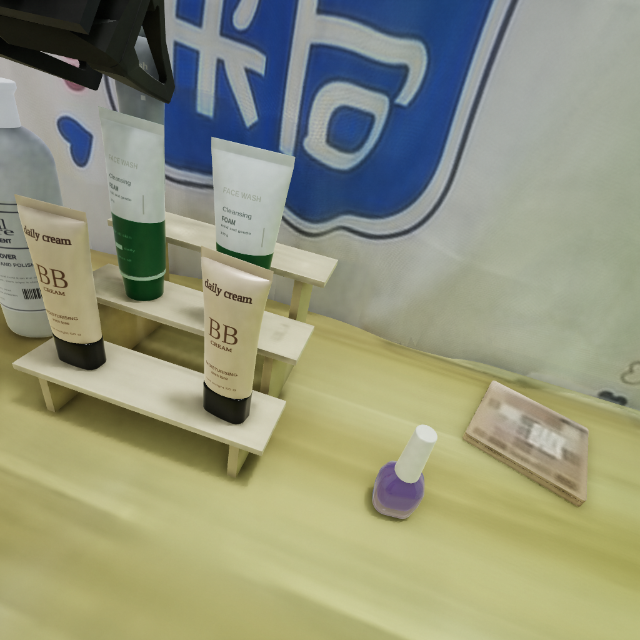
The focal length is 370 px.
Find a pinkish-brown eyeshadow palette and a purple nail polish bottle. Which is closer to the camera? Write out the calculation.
Pinkish-brown eyeshadow palette: at (554, 450), depth ≈ 33.9 cm
Purple nail polish bottle: at (387, 492), depth ≈ 25.3 cm
Depths: 25.3 < 33.9
Closer to the camera: purple nail polish bottle
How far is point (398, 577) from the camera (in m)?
0.236
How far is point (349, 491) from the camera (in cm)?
27.9
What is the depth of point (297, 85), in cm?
32.0
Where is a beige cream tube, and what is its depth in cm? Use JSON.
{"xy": [234, 319], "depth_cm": 21.1}
